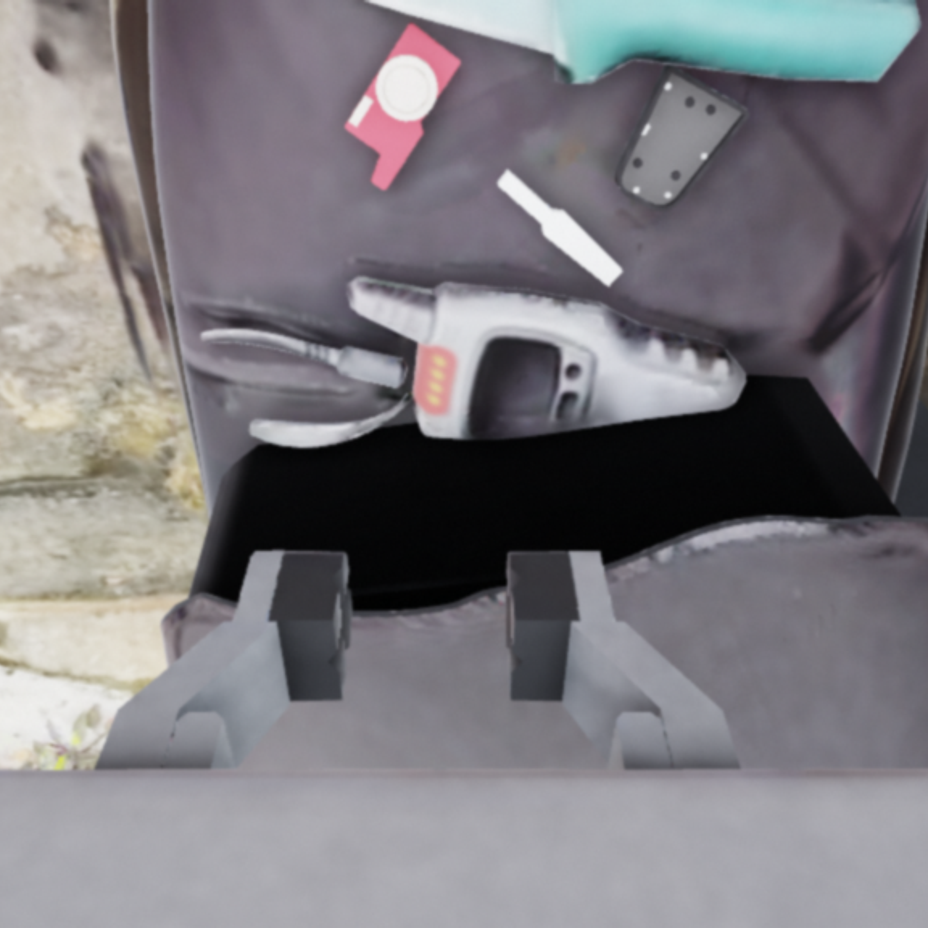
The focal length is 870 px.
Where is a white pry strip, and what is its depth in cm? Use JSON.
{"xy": [556, 229], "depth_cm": 28.4}
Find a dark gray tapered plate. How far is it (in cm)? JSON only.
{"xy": [667, 124], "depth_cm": 26.5}
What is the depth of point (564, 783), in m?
0.094
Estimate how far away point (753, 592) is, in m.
0.250
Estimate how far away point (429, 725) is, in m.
0.244
